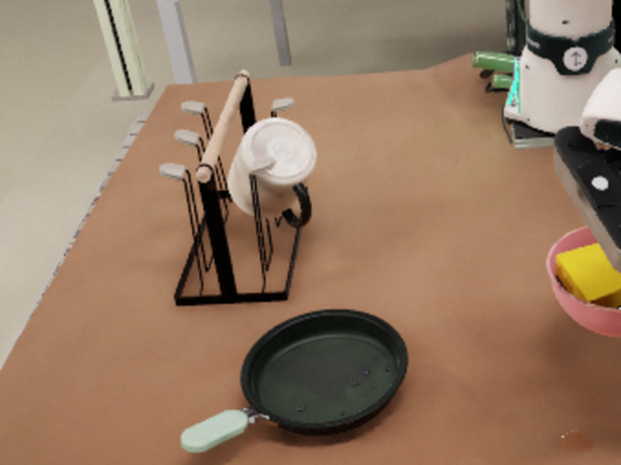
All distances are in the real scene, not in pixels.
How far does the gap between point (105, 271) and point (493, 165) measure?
52.1 cm

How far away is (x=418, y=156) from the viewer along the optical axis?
1.268 meters

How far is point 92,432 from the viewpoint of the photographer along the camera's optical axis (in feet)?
3.023

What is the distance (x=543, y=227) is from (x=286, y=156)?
12.81 inches

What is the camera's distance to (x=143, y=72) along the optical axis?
1549mm

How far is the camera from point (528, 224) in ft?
3.609

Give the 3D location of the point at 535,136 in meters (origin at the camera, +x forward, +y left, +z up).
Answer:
(1.261, -0.317, 0.135)

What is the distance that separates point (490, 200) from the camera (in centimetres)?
115.4

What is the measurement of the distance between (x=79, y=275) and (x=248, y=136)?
290 mm

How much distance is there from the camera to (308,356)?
95.9cm

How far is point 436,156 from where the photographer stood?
126.1 centimetres

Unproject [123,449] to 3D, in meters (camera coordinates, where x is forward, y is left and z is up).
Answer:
(0.897, 0.175, -0.205)

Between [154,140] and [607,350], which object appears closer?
[607,350]

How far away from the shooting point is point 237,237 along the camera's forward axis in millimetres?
1166

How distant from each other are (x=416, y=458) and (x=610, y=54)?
669mm

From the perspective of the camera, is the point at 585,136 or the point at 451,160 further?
the point at 451,160

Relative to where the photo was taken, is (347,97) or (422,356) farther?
(347,97)
